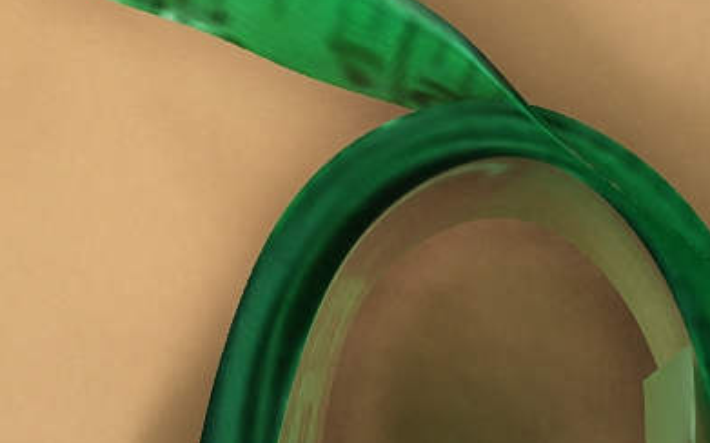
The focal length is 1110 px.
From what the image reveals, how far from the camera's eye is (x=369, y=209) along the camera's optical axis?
9.2 centimetres

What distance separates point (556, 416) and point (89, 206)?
5.6 centimetres

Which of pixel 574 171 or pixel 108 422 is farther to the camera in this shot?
pixel 108 422

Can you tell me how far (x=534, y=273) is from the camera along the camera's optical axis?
121mm

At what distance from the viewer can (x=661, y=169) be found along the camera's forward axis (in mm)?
124

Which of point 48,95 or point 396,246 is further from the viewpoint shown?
point 48,95

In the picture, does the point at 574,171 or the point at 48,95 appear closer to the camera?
the point at 574,171

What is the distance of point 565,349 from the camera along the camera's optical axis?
119 mm

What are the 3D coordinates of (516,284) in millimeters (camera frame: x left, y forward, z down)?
(-18, 121, 7)

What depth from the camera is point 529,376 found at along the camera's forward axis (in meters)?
0.12

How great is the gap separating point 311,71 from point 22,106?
0.04 meters

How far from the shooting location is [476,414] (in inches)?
4.60

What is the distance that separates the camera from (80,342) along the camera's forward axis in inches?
4.76

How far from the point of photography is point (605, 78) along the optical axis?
5.02 inches

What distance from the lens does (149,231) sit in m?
0.12

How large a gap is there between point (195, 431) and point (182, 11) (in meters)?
0.04

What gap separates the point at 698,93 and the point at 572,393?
0.04m

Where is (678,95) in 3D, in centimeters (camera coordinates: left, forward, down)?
(-3.7, 12.7, -1.5)

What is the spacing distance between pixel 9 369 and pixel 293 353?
0.147ft

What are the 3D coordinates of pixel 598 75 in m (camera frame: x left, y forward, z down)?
(-0.028, 0.128, -0.017)
